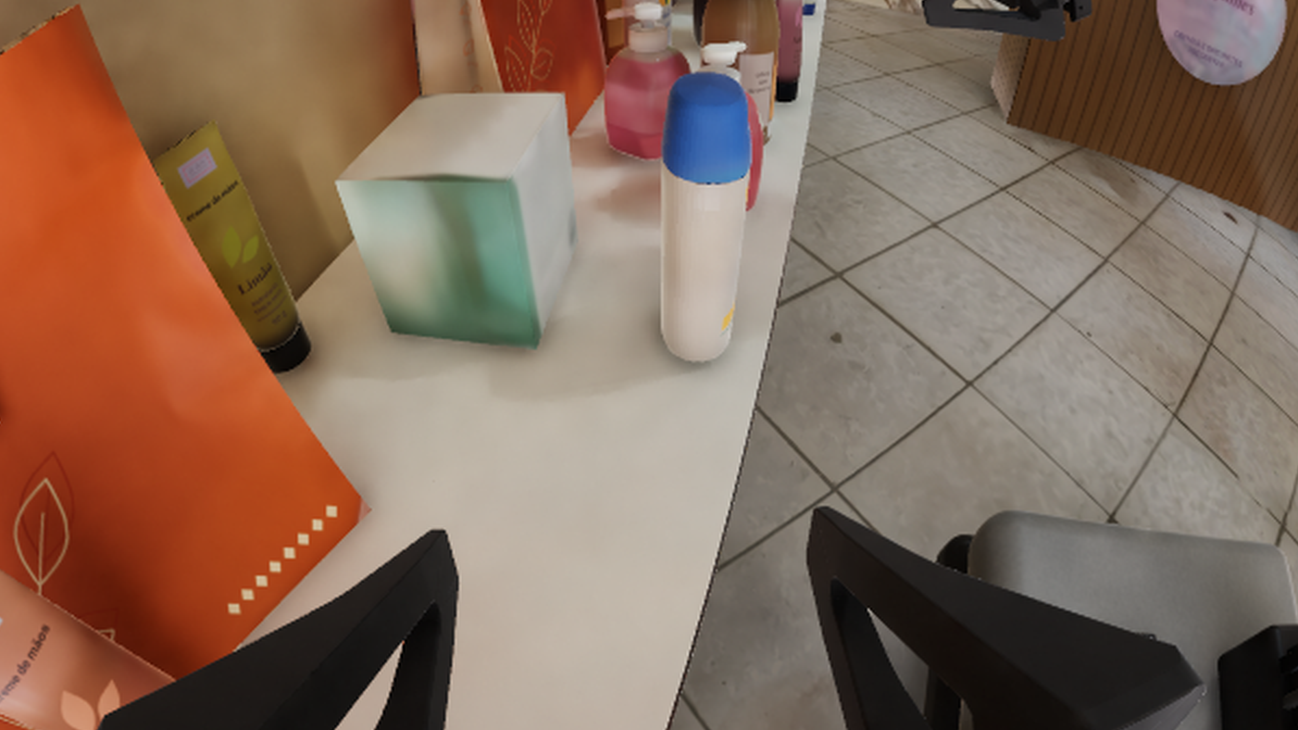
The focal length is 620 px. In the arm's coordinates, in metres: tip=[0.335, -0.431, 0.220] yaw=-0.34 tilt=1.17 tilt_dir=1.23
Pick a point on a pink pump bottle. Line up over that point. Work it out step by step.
Pink pump bottle: pixel (649, 85)
Where the gripper would land: (639, 682)
Offset right in the image ≈ 0.033 m
Offset up in the image ≈ 0.361 m
Image right, in the arm's axes = (cos(yaw), sin(yaw)) = (cos(-0.34), sin(-0.34)) = (0.943, -0.333)
Image up, in the arm's axes = (-sin(yaw), cos(yaw)) = (0.333, 0.943)
Move = offset right · image right + offset up · image up = 0.033 · (0.943, -0.333) + 0.361 · (0.333, 0.943) = (0.151, 0.329) m
New position = tip + move = (0.335, -0.431) + (0.151, 0.329) = (0.486, -0.102) m
Length of the move = √(0.151² + 0.329²) = 0.362 m
Lined up before moving (within 0.02 m)? 0.362 ≥ 0.02, so no
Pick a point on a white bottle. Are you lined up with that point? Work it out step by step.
White bottle: pixel (688, 270)
Where the gripper would land: (639, 682)
Offset right in the image ≈ 0.033 m
Offset up in the image ≈ 0.157 m
Image right, in the arm's axes = (cos(yaw), sin(yaw)) = (cos(-0.34), sin(-0.34)) = (0.943, -0.333)
Image up, in the arm's axes = (-sin(yaw), cos(yaw)) = (0.333, 0.943)
Move = offset right · image right + offset up · image up = 0.033 · (0.943, -0.333) + 0.157 · (0.333, 0.943) = (0.083, 0.137) m
New position = tip + move = (0.335, -0.431) + (0.083, 0.137) = (0.418, -0.294) m
Length of the move = √(0.083² + 0.137²) = 0.160 m
Lined up (within 0.02 m)? 0.160 ≥ 0.02, so no
